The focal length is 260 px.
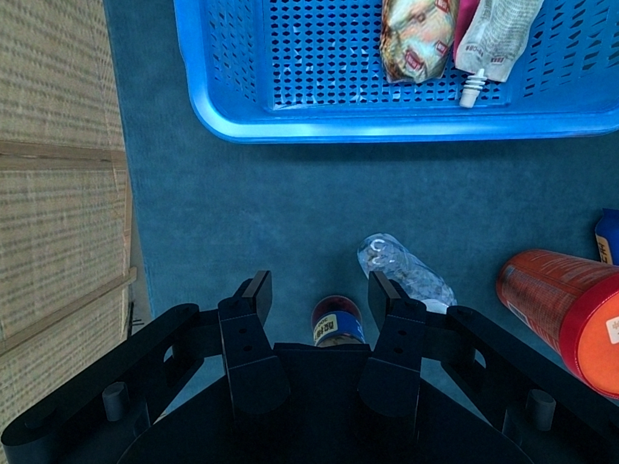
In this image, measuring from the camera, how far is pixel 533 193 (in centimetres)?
31.1

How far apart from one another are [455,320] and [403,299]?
0.02 m

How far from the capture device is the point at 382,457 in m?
0.05

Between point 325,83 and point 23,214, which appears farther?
point 23,214

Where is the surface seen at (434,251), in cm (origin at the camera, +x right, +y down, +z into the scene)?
(16.0, 2.4, 33.1)

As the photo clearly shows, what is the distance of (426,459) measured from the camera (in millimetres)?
49

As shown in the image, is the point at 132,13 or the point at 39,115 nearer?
the point at 132,13

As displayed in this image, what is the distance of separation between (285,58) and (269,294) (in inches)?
10.47

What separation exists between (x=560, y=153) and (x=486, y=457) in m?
0.38

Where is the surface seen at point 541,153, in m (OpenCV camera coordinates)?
(0.269, -0.091, 0.301)

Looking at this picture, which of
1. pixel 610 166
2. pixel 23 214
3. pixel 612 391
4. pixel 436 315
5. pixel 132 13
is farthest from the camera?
pixel 23 214

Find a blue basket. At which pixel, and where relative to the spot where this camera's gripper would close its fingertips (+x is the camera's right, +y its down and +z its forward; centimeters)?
(245,124), offset (-5.6, -11.6, 5.1)

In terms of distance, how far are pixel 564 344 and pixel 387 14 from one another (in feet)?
1.13

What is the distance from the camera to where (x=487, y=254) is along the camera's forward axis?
1.082ft

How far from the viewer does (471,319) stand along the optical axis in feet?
0.31

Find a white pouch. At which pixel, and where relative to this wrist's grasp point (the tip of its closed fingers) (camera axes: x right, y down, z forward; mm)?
[485,51], offset (163, -207, 99)

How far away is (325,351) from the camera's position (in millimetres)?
80

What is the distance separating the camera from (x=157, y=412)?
0.08 m

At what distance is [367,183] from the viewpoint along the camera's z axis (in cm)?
31.4
